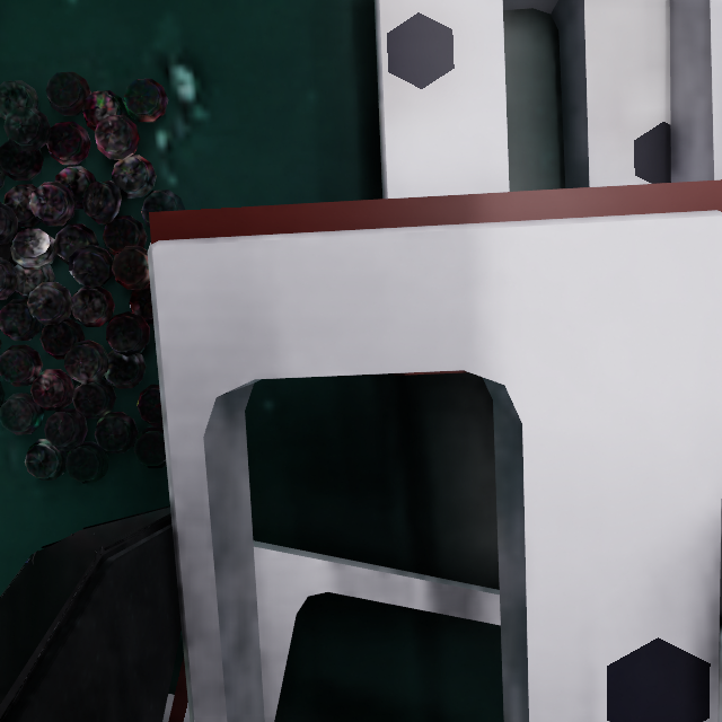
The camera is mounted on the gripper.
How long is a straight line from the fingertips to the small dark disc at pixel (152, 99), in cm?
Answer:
12.3
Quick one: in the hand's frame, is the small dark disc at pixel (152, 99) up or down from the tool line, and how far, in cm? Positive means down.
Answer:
-5.0
